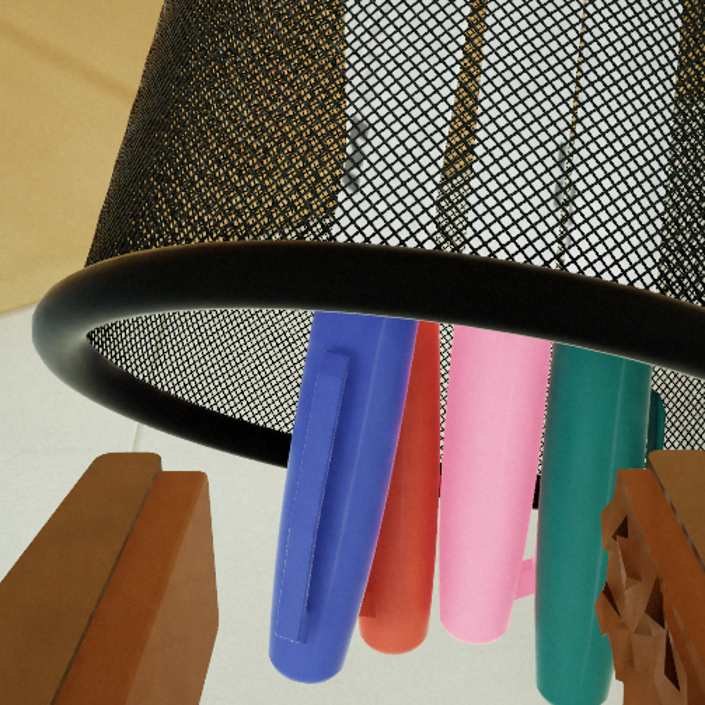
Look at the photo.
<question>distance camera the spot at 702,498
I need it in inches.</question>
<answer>2.3</answer>
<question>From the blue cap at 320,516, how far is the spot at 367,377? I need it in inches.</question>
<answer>0.7</answer>
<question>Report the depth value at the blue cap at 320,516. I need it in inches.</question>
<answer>5.0</answer>
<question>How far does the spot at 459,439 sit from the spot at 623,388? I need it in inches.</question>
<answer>0.9</answer>
